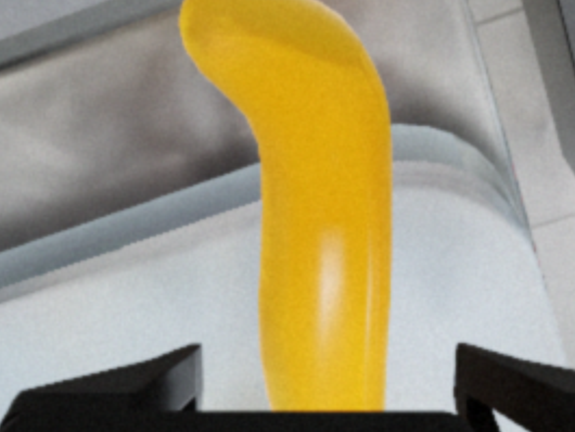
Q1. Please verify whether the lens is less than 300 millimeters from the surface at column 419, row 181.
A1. Yes.

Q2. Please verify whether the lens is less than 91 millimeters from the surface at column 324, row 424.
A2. No.

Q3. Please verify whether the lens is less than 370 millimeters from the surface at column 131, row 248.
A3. Yes.

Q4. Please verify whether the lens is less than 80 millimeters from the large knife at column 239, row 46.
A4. No.

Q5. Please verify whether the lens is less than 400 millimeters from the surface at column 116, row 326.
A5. Yes.

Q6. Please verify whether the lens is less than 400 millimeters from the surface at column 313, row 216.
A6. Yes.

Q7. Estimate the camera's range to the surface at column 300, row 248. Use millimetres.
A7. 189

